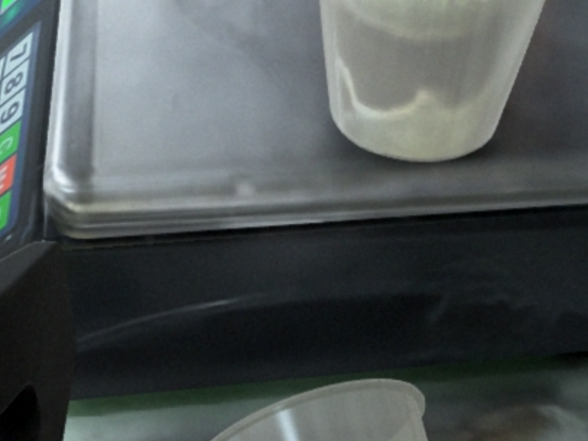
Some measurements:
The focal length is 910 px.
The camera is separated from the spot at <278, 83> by 294 millimetres.
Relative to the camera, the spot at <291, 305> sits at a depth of 306 millimetres.
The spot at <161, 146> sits 271 millimetres from the camera.
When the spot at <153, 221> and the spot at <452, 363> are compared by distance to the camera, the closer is the spot at <153, 221>.
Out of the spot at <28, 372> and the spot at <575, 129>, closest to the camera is the spot at <28, 372>.
